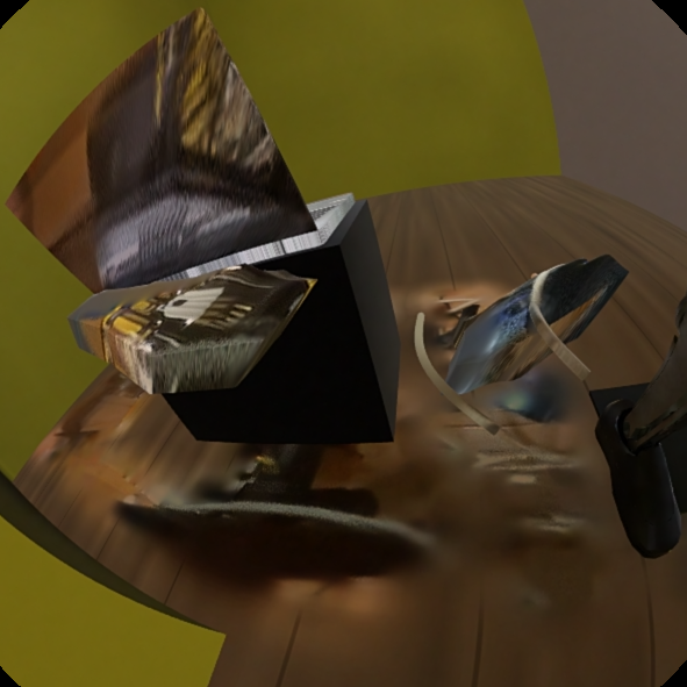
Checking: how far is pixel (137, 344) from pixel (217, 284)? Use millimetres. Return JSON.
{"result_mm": 89}
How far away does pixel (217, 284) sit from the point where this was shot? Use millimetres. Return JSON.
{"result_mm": 268}
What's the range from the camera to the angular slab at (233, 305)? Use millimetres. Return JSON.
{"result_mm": 243}
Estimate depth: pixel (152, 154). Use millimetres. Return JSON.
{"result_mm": 193}
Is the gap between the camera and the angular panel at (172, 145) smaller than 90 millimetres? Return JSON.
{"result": false}
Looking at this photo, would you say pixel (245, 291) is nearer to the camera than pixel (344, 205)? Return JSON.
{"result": true}
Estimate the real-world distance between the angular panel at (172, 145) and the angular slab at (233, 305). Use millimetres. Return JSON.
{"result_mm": 140}
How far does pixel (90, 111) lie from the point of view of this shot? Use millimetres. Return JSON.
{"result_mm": 148}
